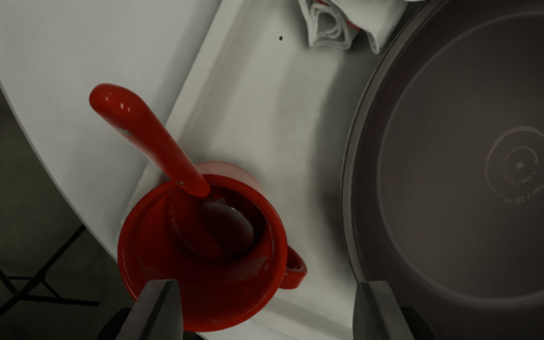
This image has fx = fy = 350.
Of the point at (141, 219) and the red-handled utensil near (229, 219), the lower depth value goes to the point at (141, 219).
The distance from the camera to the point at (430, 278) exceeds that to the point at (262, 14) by 4.6 centimeters.
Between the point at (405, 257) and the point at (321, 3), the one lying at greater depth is the point at (405, 257).
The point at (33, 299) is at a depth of 85.4 centimeters.
